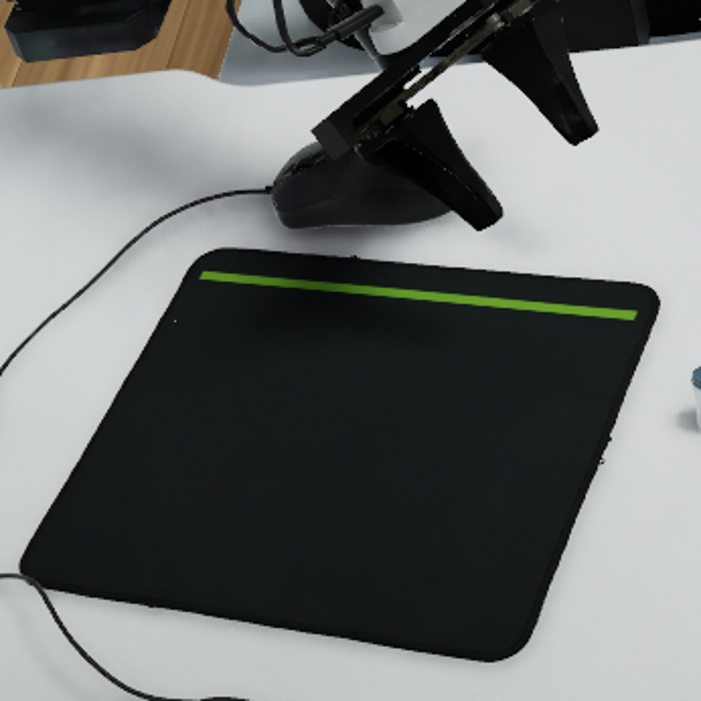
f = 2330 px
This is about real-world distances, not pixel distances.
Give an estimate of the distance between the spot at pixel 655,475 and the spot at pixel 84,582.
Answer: My estimate is 1.0 ft.
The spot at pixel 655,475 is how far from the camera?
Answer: 3.7 ft or so.
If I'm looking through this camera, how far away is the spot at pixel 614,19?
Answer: Around 4.9 ft.
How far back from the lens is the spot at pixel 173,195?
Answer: Roughly 4.5 ft.
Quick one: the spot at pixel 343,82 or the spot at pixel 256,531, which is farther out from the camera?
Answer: The more distant is the spot at pixel 343,82.
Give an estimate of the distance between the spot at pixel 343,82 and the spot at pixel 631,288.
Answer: Roughly 0.9 ft.
